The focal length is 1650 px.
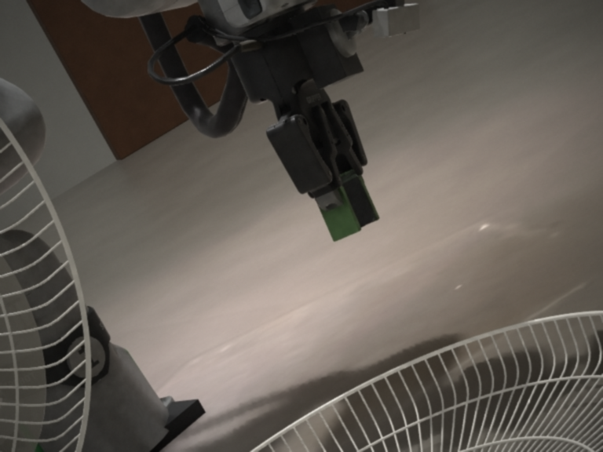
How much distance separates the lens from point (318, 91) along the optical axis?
1332 mm

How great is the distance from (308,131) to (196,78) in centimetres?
10.2

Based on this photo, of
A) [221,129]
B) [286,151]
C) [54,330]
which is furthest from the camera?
[54,330]

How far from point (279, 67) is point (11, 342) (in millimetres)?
474

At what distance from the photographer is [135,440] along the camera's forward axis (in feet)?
5.262

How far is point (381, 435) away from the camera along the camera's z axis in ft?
4.278

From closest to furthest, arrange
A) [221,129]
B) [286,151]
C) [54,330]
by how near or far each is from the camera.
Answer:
1. [286,151]
2. [221,129]
3. [54,330]

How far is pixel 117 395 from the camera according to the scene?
5.276ft

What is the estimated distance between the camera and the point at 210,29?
1312mm

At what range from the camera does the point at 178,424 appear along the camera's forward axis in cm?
164.4

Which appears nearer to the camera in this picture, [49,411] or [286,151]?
[286,151]

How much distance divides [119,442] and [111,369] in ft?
0.239

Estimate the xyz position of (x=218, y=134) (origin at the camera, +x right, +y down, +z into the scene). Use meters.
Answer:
(-0.071, -0.078, 1.415)

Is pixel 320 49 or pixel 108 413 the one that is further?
pixel 108 413

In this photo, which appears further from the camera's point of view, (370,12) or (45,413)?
(45,413)

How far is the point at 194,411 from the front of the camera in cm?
165.8

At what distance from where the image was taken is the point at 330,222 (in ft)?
4.258

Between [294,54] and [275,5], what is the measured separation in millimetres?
62

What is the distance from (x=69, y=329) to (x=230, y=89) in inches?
13.79

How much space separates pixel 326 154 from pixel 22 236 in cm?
41.6

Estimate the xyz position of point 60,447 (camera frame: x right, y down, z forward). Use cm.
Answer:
(-23.3, 21.4, 159.3)

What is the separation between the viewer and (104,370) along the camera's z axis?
1.602 meters

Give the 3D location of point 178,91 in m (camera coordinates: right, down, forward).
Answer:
(-0.110, -0.121, 1.483)
